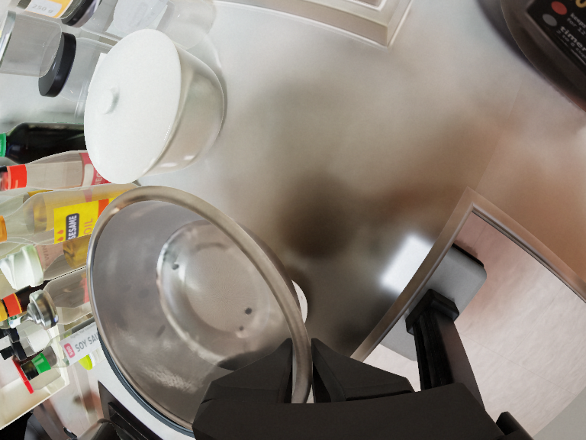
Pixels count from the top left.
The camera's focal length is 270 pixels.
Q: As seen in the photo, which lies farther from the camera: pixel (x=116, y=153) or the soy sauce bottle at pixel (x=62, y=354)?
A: The soy sauce bottle at pixel (x=62, y=354)
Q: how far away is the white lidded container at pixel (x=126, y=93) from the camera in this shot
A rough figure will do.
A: 21 cm
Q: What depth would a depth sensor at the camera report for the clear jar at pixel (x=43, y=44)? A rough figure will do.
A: 18 cm
